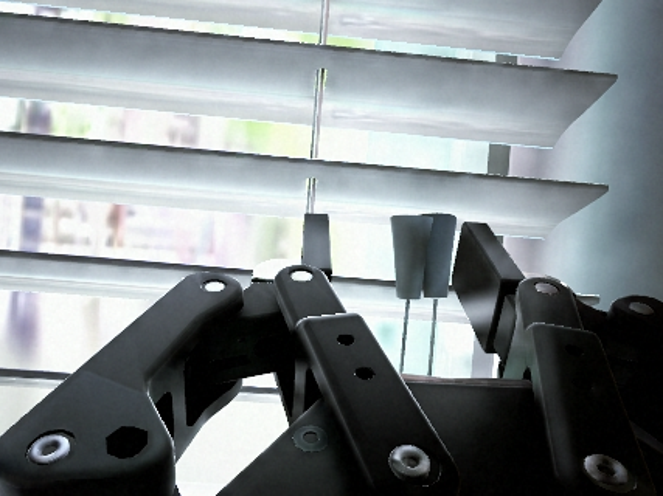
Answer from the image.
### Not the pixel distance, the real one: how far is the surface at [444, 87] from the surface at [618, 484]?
Approximately 7.3 inches.

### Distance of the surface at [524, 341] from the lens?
Approximately 4.3 inches.

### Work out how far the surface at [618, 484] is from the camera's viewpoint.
Approximately 2.8 inches.

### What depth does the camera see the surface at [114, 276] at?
Approximately 8.7 inches.

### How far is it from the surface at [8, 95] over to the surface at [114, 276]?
Approximately 4.0 inches.

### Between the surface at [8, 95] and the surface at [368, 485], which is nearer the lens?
The surface at [368, 485].

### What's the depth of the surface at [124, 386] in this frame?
Approximately 3.3 inches.

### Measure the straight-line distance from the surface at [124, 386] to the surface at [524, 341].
Approximately 2.9 inches.

